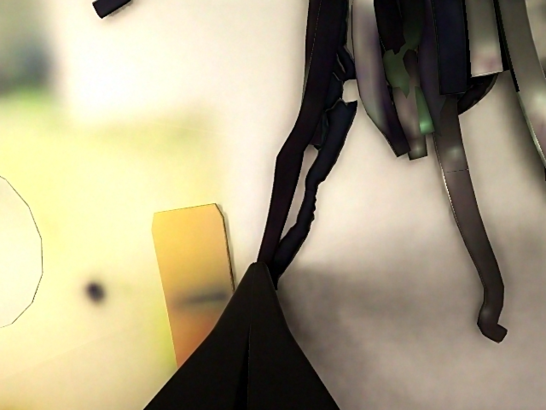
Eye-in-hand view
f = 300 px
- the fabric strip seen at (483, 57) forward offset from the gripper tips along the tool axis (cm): 2.5
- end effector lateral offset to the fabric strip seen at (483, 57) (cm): 6.3 right
